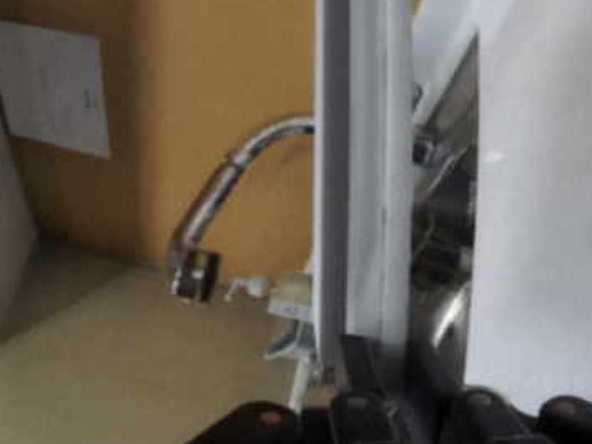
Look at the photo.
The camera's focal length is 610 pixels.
What's the z-distance of the sink faucet @ (x=192, y=266) from the camera? Roughly is fine. 24 inches
Is point (x=572, y=210) further back in the scene than the grey rectangular slab @ (x=371, y=92)? (yes/no) yes
what's the real distance point (x=518, y=341) to point (x=278, y=263)
Roughly is fine. 39 inches
farther from camera: point (x=409, y=2) or point (x=278, y=263)? point (x=278, y=263)
Are the camera and point (x=286, y=9) separated by more than 67 inches? (yes/no) no
